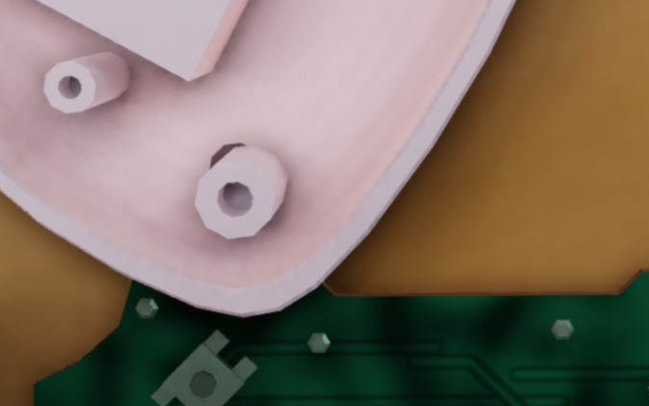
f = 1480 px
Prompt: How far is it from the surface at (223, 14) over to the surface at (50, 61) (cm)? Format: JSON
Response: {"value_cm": 1.9}

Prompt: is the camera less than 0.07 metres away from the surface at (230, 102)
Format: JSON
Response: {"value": false}

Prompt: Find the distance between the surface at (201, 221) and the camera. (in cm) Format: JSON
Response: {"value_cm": 11.9}

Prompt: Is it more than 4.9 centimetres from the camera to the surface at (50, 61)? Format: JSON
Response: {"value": true}

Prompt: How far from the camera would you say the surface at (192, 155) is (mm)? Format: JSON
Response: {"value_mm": 120}

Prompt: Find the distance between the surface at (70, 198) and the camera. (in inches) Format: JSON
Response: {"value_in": 4.5}

